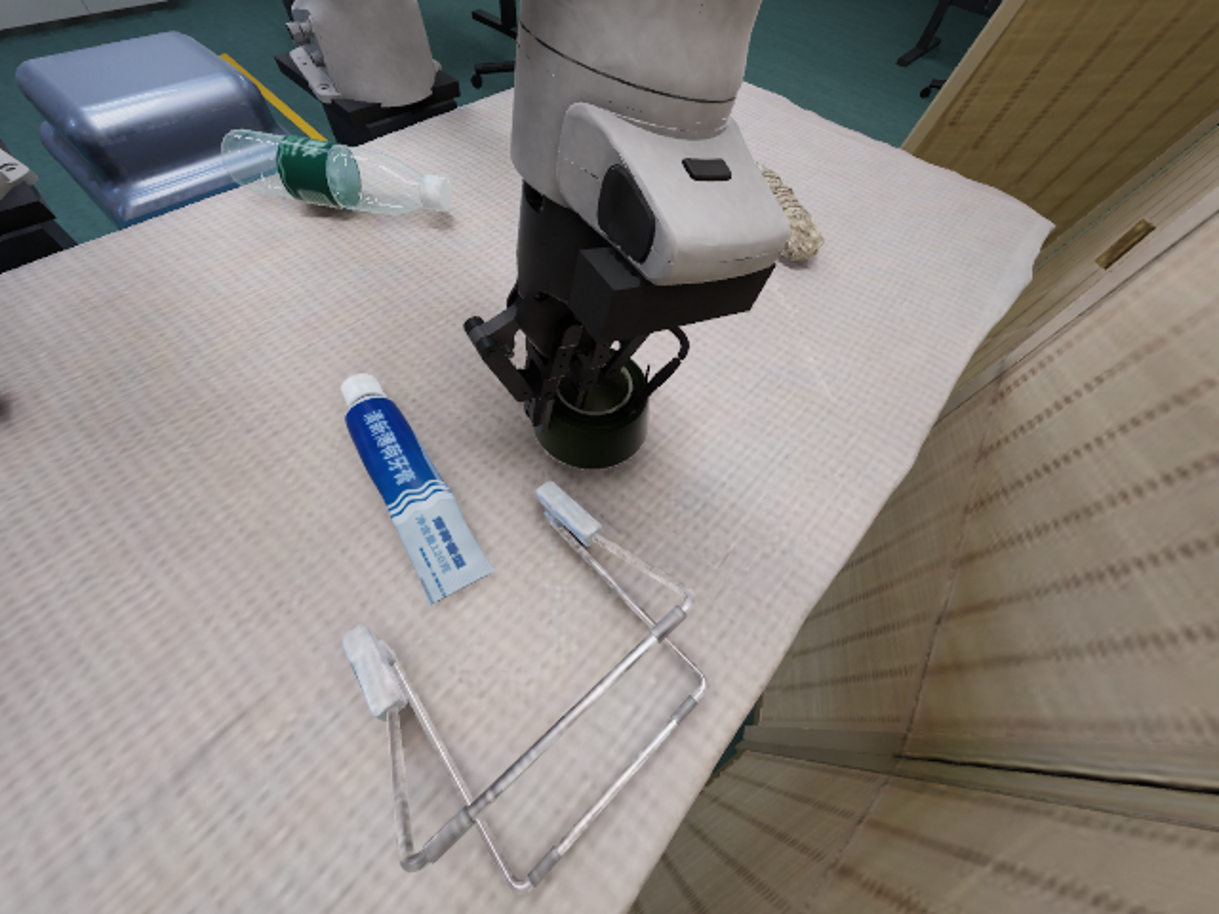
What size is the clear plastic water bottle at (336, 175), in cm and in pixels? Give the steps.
Physical size ≈ 20.2 cm
Edge pixels: (221, 155), (418, 190)
Size in pixels = √((418 − 221)² + (190 − 155)²) = 200 px
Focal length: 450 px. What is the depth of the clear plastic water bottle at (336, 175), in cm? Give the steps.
Depth = focal length × physical size ÷ size in pixels = 450 × 20.2 ÷ 200 = 45.5 cm
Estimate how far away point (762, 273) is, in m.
0.203
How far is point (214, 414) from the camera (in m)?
0.366
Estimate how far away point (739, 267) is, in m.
0.172
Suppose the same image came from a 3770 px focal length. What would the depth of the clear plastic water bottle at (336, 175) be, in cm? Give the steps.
Depth = focal length × physical size ÷ size in pixels = 3770 × 20.2 ÷ 200 = 380.8 cm
